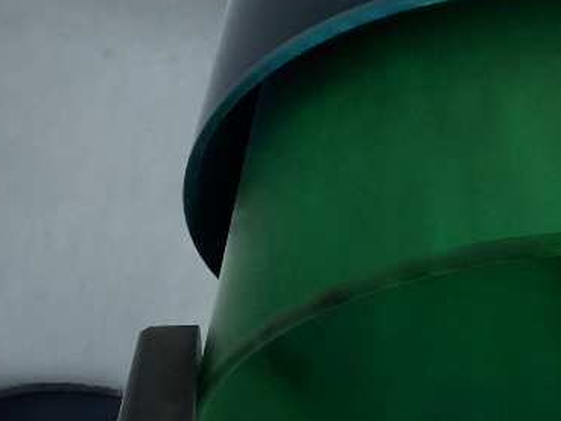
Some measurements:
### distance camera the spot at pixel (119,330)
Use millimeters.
356

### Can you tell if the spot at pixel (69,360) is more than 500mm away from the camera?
no

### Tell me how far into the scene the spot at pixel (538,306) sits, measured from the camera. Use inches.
7.9

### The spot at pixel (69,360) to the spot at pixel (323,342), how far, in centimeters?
18.9

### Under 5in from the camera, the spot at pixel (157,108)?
no

